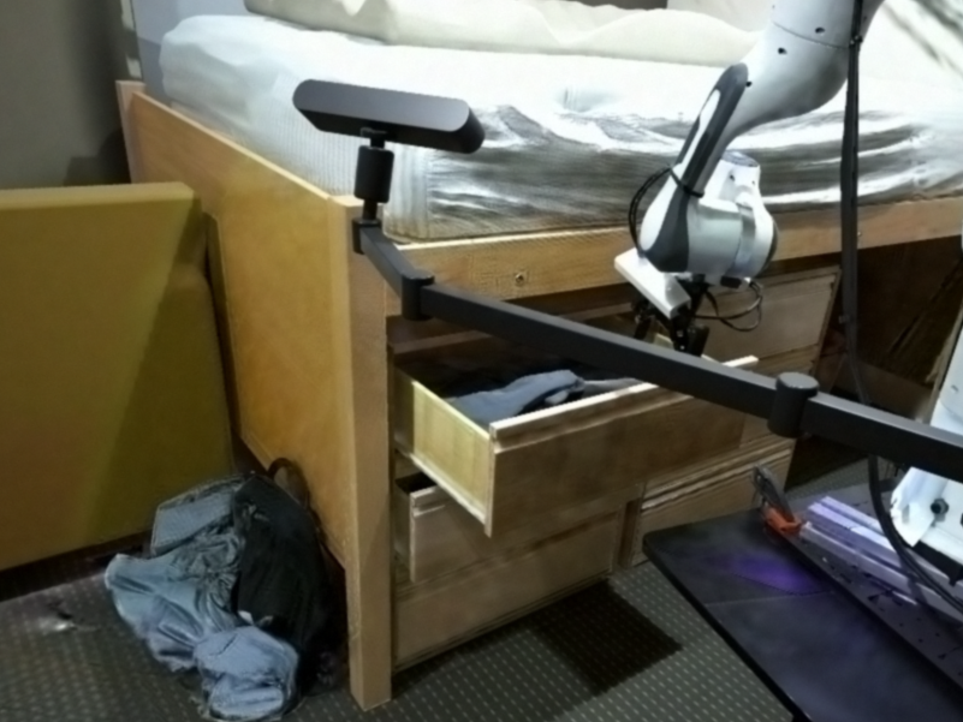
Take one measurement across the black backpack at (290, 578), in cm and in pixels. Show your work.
Real size ≈ 45.7 cm
Opposite edges: (284, 457), (296, 677)
Size in the image = √((296 − 284)² + (677 − 457)²) = 220 px
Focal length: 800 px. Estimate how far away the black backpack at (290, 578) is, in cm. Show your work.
Distance = focal length × real size / size in the image = 800 × 45.7 / 220 = 166.2 cm
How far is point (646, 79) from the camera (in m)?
1.516
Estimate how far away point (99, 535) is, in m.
1.844
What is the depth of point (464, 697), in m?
1.695
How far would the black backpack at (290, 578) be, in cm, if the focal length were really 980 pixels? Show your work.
Distance = focal length × real size / size in the image = 980 × 45.7 / 220 = 203.6 cm
